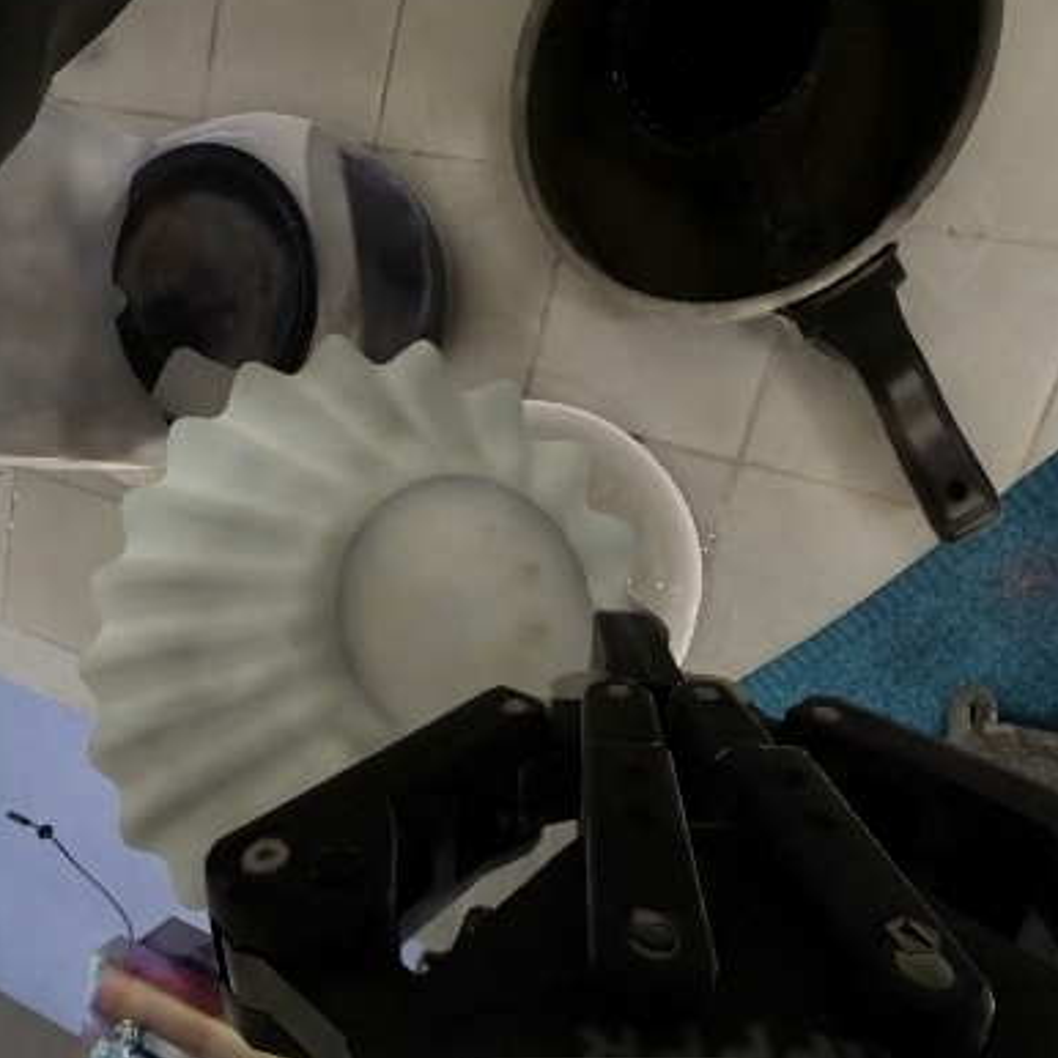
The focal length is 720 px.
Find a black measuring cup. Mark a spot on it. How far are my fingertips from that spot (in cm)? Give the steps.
Where the fingertips would meet: pixel (622, 649), depth ≈ 16.9 cm
Black measuring cup: pixel (733, 39), depth ≈ 31.2 cm
Ahead = object depth − fingertip depth = 31.2 − 16.9 = 14.3 cm
Right of the fingertips ≈ 7.3 cm
Down from the fingertips ≈ -25.8 cm
Straight-line distance = √(ahead² + right² + down²) = √(14.3² + 7.3² + (-25.8)²) = 30.4 cm
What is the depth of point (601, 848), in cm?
8.1
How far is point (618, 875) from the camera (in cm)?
7.7
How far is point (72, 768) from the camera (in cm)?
178.2
